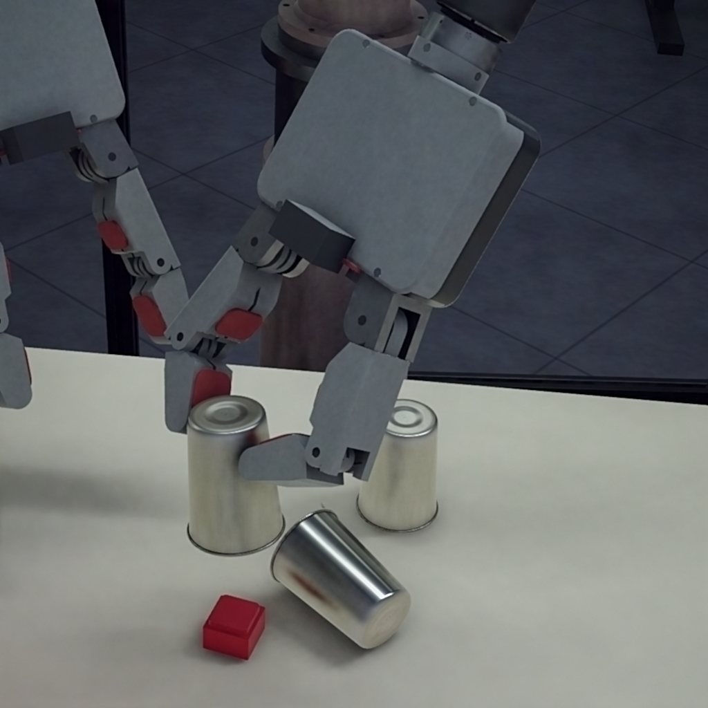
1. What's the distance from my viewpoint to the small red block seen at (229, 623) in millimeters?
890 millimetres.
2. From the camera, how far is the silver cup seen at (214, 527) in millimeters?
829 millimetres.
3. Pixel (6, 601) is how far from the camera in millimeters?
928 millimetres.
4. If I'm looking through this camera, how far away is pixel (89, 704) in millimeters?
859 millimetres.
